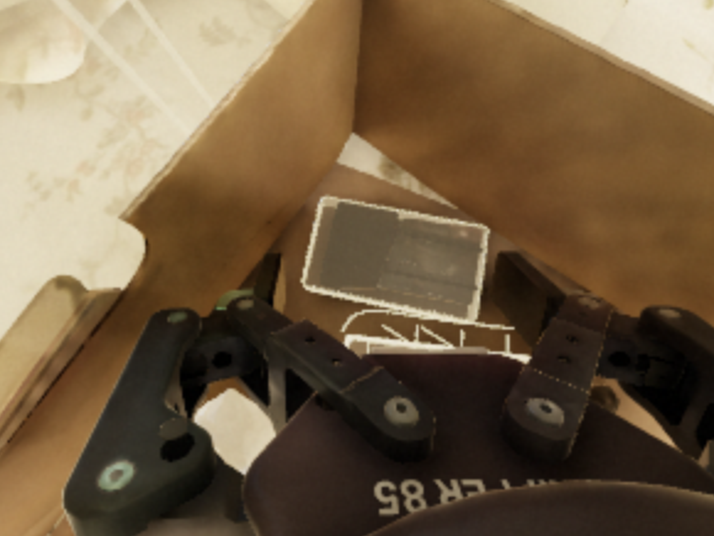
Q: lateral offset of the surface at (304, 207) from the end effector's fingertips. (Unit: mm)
36 left
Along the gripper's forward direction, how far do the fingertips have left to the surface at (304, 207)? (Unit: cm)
2.7
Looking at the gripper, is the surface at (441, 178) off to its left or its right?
right
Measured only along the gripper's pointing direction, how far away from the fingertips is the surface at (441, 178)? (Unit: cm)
1.4
